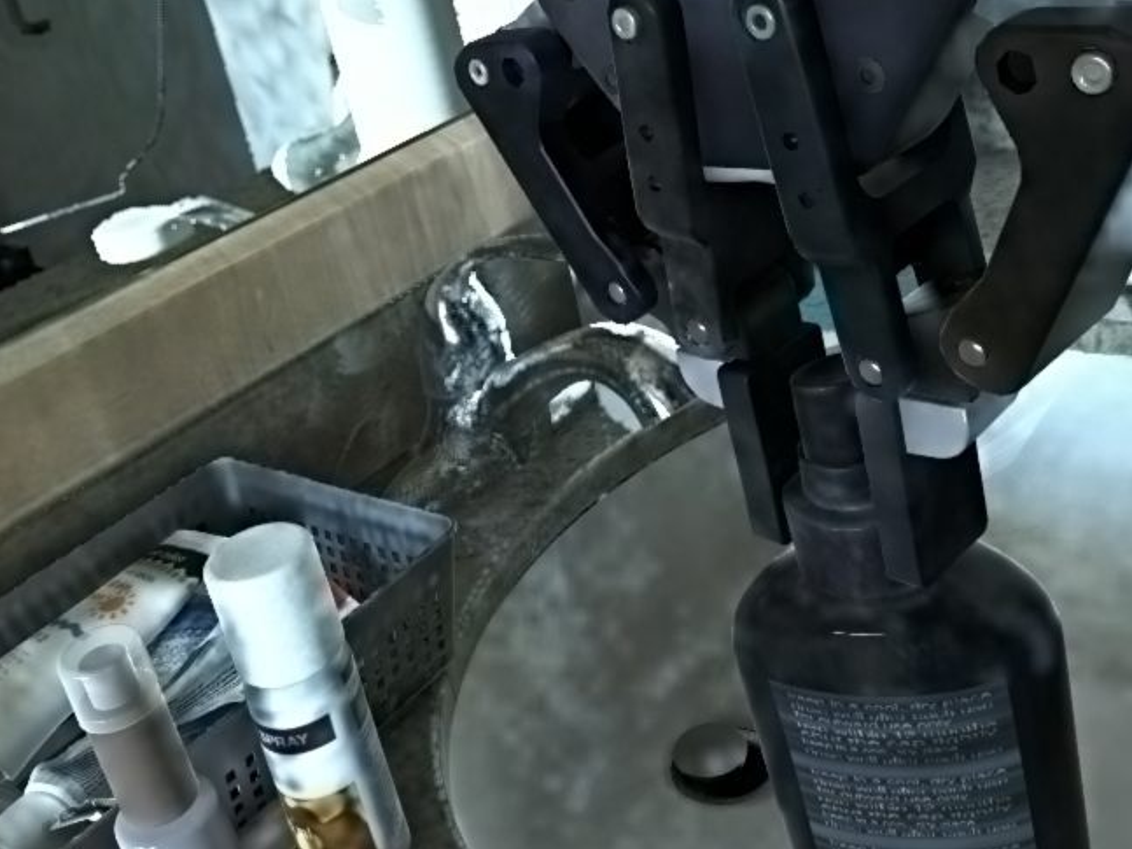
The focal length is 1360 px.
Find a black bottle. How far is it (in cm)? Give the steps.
Location: (940, 755)
Edges: (770, 782), (1070, 695)
Size in pixels = √((1070 - 770)² + (782 - 695)²) = 312 px
True size ≈ 5.9 cm
Distance = focal length · true size / size in pixels = 1360 · 5.9 / 312 = 25.7 cm
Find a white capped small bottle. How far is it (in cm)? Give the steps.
Location: (314, 788)
Edges: (276, 790), (384, 754)
Size in pixels = √((384 - 276)² + (790 - 754)²) = 114 px
True size ≈ 3.5 cm
Distance = focal length · true size / size in pixels = 1360 · 3.5 / 114 = 41.8 cm
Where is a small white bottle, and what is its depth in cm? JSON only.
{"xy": [161, 832], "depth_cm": 37.9}
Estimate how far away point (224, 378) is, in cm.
61.2
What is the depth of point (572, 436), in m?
0.68
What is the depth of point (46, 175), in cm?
55.6
